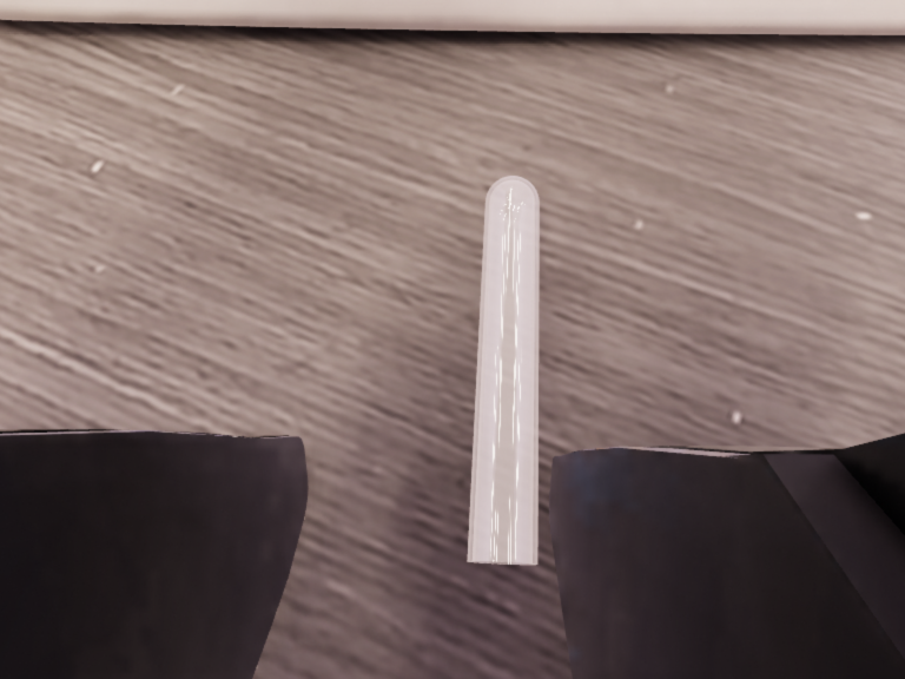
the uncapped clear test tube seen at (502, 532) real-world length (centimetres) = 7.5
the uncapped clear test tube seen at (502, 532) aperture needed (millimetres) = 11
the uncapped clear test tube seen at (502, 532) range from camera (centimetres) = 10.0
